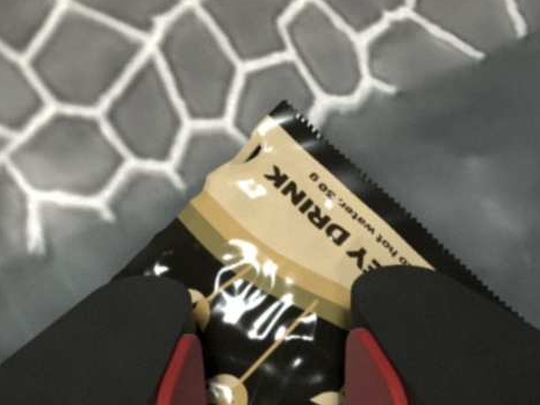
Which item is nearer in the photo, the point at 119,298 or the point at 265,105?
the point at 119,298

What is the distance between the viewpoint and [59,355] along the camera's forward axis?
0.130 metres

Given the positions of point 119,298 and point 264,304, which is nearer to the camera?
point 119,298

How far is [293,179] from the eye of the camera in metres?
0.203

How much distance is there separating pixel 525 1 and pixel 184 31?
114 millimetres

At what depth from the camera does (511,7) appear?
8.85 inches

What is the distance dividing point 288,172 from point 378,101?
40 mm

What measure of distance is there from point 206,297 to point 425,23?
116mm

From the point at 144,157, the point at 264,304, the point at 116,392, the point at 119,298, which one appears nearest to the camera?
the point at 116,392

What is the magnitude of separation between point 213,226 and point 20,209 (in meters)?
0.064

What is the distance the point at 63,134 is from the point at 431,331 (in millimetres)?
136

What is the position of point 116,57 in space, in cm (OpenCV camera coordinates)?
(-5.1, -4.8, 21.8)

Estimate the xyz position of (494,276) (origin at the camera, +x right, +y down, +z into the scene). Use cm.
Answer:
(7.0, 2.3, 20.8)

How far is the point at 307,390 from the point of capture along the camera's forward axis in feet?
0.612

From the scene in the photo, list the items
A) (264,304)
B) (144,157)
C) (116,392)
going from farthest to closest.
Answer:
(144,157)
(264,304)
(116,392)

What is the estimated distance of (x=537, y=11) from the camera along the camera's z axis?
0.225m

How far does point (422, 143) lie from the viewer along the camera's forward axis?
215 mm

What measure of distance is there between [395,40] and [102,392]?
153mm

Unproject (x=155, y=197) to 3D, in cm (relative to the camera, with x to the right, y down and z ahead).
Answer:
(-3.7, -0.2, 21.0)

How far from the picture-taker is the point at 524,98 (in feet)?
0.719

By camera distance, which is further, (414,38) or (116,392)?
(414,38)

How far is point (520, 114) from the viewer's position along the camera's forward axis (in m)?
0.218

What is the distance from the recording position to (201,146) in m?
0.213
